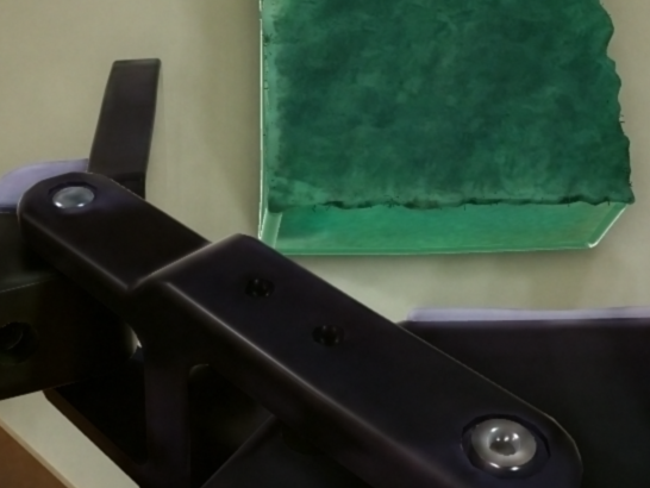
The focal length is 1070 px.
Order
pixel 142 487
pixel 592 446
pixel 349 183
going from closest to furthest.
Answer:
pixel 592 446
pixel 142 487
pixel 349 183

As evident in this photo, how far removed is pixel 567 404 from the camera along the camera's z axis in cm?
9.4

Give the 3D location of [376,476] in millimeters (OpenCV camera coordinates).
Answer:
(4, 18, 82)

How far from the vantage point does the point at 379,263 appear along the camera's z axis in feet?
0.62

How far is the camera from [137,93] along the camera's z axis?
0.466ft

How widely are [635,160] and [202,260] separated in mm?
124

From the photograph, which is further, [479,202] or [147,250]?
[479,202]

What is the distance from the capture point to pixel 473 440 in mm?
79

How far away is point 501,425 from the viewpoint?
0.262ft

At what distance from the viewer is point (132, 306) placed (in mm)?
101

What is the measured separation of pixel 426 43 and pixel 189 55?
1.86 inches

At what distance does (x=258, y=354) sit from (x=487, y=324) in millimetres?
26

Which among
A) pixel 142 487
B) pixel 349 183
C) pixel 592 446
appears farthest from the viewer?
pixel 349 183

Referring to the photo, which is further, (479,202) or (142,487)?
(479,202)

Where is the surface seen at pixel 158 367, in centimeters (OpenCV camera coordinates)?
(-1.6, 1.2, 10.2)

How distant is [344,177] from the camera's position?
0.17m

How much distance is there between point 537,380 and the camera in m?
0.10

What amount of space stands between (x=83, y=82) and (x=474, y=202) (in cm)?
7.7

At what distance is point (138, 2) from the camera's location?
20.5 cm

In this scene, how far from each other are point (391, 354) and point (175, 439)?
2.8cm

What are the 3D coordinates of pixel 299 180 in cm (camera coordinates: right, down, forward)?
(-0.4, -1.0, 17.1)

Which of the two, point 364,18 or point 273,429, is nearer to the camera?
point 273,429

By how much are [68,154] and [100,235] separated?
8.9 centimetres
